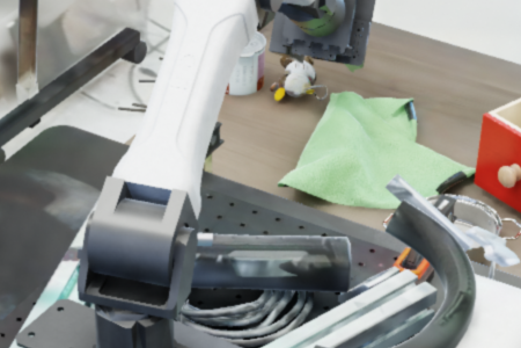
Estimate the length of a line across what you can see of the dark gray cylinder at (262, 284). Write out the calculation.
True size ≈ 10.2 cm
Endpoints: (261, 345), (264, 235)
Size in pixels = √((264 - 261)² + (345 - 235)²) = 110 px
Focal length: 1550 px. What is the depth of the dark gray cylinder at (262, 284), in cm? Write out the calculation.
Distance from the camera = focal length · true size / size in pixels = 1550 · 10.2 / 110 = 143.7 cm
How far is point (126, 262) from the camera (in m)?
1.193
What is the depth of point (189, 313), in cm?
135.3
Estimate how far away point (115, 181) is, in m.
1.205
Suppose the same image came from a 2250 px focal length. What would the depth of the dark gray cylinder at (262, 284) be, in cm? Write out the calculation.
Distance from the camera = focal length · true size / size in pixels = 2250 · 10.2 / 110 = 208.6 cm
